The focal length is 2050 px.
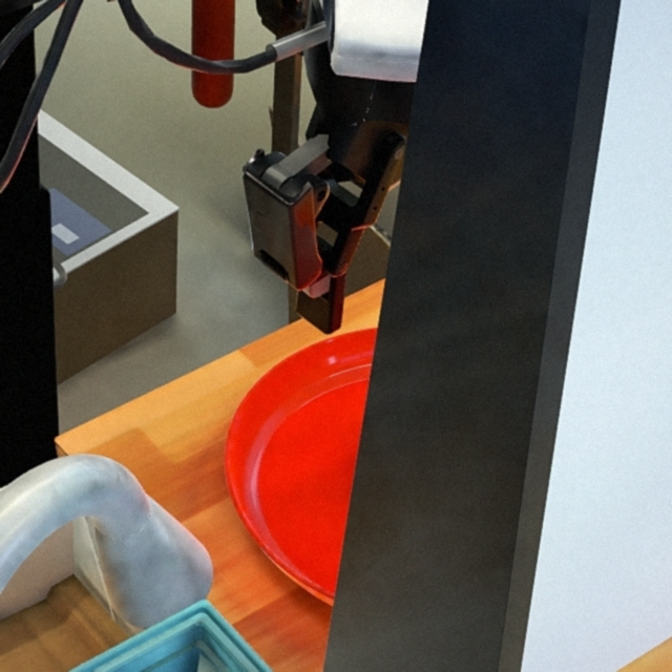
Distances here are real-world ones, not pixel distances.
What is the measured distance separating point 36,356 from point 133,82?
3.112 ft

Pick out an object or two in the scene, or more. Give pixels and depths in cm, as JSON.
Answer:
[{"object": "grey faucet spout", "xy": [171, 571], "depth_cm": 69.2}]

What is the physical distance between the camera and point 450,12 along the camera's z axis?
572mm

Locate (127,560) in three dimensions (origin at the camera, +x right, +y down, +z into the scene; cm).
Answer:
(-6.9, 7.4, 68.0)

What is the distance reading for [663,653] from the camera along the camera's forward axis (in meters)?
0.873

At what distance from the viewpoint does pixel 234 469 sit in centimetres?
91.5

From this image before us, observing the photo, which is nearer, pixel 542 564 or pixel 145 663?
pixel 145 663

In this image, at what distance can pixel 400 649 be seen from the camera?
29.30 inches

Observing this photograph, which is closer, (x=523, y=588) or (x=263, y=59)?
(x=523, y=588)

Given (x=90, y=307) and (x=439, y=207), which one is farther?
(x=90, y=307)

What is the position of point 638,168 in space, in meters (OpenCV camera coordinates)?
(0.094, -0.052, 0.634)

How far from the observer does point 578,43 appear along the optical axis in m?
0.532

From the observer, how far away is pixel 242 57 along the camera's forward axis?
2.161 m

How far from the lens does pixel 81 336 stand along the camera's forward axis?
176.3 cm

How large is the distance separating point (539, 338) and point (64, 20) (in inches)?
8.24

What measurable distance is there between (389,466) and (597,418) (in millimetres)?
76

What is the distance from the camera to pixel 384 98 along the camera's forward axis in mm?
799

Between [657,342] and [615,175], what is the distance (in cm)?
9.8
